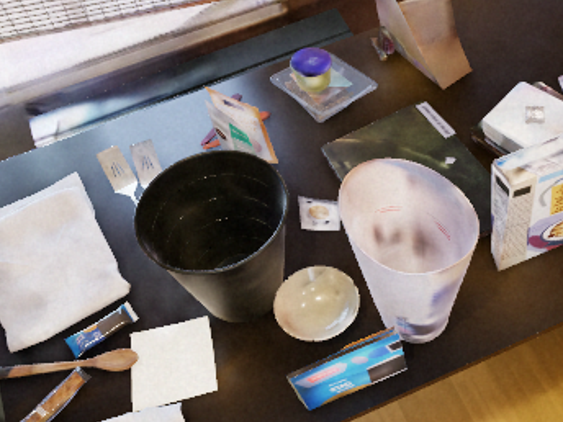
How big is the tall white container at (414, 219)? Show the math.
Physical size ≈ 30.1 cm
Opposite edges: (385, 159), (448, 315)
Size in the image = √((448 − 385)² + (315 − 159)²) = 168 px
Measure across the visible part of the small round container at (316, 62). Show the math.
Physical size ≈ 9.8 cm
Opposite edges: (289, 62), (331, 62)
Size in the image = 331 − 289 = 42 px
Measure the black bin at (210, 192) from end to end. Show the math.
Physical size ≈ 29.1 cm
Opposite edges: (203, 305), (216, 150)
Size in the image = √((216 − 203)² + (305 − 150)²) = 156 px
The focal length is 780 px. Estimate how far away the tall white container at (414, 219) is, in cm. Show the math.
Distance from the camera = focal length × physical size / size in the image = 780 × 30.1 / 168 = 139.8 cm
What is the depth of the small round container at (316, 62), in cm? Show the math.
Distance from the camera = focal length × physical size / size in the image = 780 × 9.8 / 42 = 182.0 cm
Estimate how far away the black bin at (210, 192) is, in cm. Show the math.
Distance from the camera = focal length × physical size / size in the image = 780 × 29.1 / 156 = 145.5 cm
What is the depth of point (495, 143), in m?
1.75
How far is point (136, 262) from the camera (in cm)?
167.2
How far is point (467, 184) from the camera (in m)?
1.69
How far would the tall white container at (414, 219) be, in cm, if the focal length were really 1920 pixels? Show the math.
Distance from the camera = focal length × physical size / size in the image = 1920 × 30.1 / 168 = 344.0 cm
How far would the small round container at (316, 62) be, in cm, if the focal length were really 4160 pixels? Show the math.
Distance from the camera = focal length × physical size / size in the image = 4160 × 9.8 / 42 = 970.7 cm
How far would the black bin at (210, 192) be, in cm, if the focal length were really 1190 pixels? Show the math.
Distance from the camera = focal length × physical size / size in the image = 1190 × 29.1 / 156 = 222.0 cm
